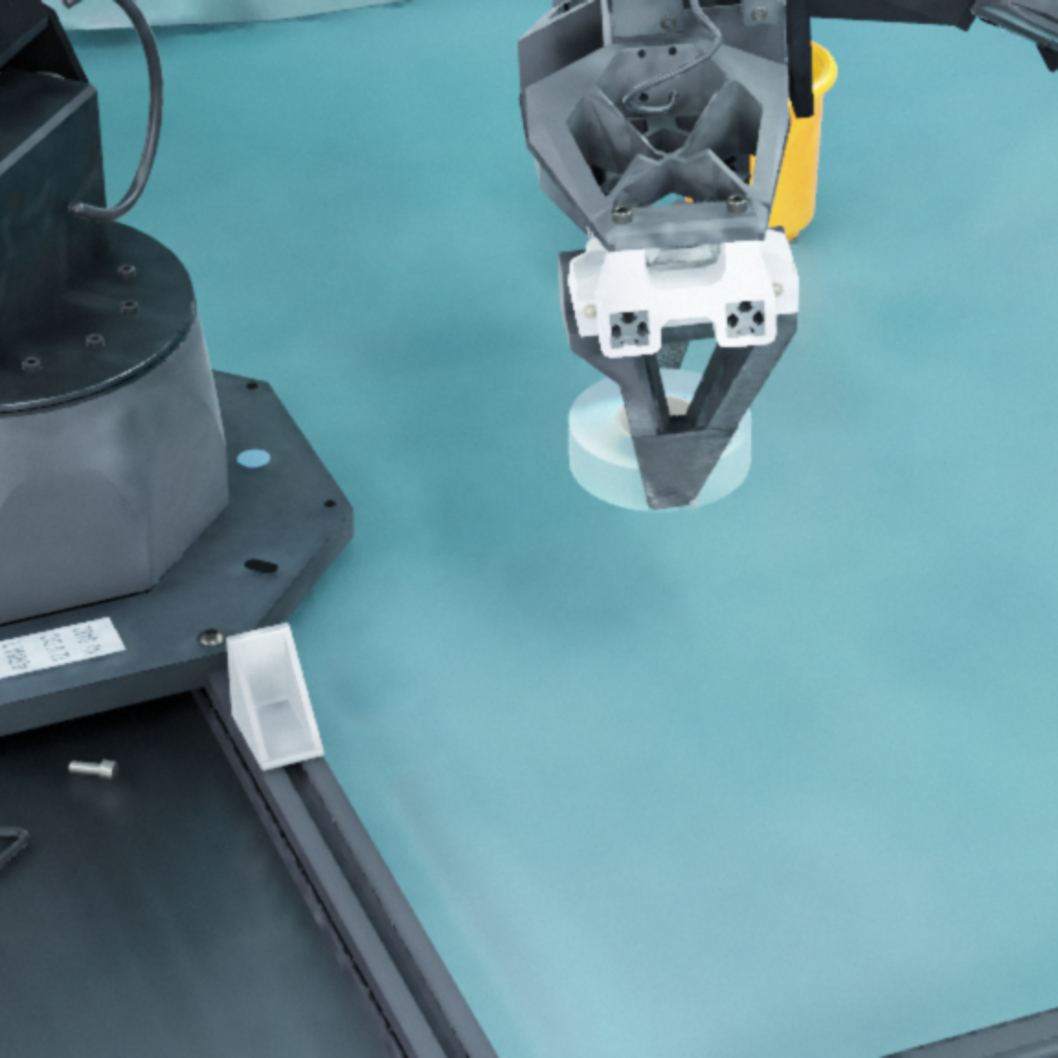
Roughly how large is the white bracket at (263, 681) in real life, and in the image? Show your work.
Real span ≈ 4.0 cm
Opposite edges: (250, 632), (286, 763)
Span in pixels = √((286 − 250)² + (763 − 632)²) = 136 px
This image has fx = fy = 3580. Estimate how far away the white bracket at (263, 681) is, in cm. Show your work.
Depth = focal length × real span ÷ span in pixels = 3580 × 4.0 ÷ 136 = 105.3 cm
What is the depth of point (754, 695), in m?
1.09
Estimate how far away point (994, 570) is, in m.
1.14
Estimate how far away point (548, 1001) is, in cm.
97.2
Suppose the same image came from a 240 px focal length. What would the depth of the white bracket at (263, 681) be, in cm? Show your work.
Depth = focal length × real span ÷ span in pixels = 240 × 4.0 ÷ 136 = 7.1 cm
